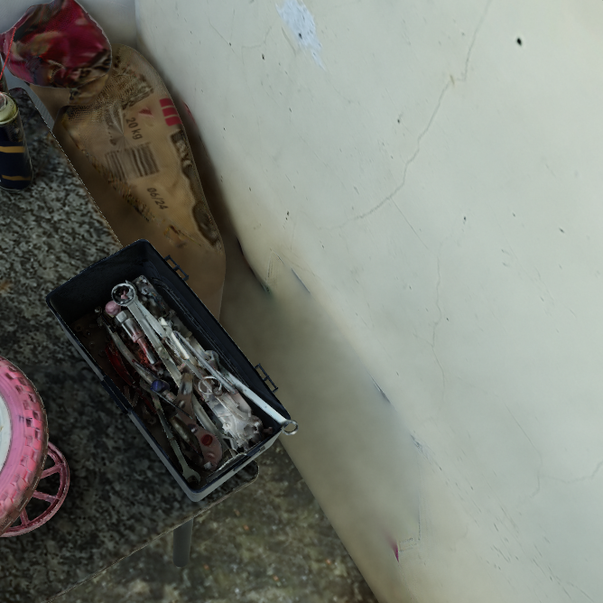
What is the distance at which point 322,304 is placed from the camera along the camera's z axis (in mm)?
1421

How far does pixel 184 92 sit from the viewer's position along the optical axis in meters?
1.54

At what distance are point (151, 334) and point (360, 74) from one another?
0.44m

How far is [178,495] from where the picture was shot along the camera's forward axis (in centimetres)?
120.0

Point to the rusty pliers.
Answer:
(208, 449)

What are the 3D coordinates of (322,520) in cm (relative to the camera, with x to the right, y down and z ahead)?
(4.3, 44.3, 195.2)

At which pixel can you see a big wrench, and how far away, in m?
[228, 405], 1.212 m

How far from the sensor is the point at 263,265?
1.59 m

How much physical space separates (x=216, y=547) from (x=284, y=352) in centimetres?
46.7

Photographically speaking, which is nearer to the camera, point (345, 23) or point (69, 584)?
point (345, 23)

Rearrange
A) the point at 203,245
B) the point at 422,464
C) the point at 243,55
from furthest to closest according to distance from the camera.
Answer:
the point at 203,245, the point at 422,464, the point at 243,55

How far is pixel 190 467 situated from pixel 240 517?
780mm

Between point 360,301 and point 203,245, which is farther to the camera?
point 203,245

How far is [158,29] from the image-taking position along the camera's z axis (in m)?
1.51

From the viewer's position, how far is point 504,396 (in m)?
1.05

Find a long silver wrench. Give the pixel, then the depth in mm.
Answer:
(172, 372), 1222 mm

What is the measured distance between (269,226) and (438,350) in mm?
426

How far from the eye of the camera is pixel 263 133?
1324 mm

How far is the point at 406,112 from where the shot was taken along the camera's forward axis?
96.2 cm

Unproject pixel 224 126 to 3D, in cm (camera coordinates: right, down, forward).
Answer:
(-11.6, -26.3, 145.0)

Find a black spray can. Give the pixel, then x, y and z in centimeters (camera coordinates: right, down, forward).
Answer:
(5,136), at (-37.5, -20.9, 122.8)
